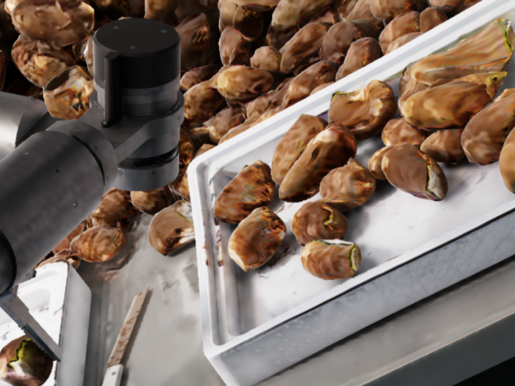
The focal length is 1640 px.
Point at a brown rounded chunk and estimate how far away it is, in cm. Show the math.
Pixel: (29, 370)
Endpoints: (0, 350), (49, 376)
Span in pixels = sqrt((49 - 0)^2 + (376 - 350)^2) = 55 px
Real span ≈ 5.0 cm
Distance from the camera = focal length * real span / span in pixels = 1640 * 5.0 / 55 = 149.1 cm
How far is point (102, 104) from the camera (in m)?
1.180
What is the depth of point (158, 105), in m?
1.172
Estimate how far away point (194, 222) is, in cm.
158.0
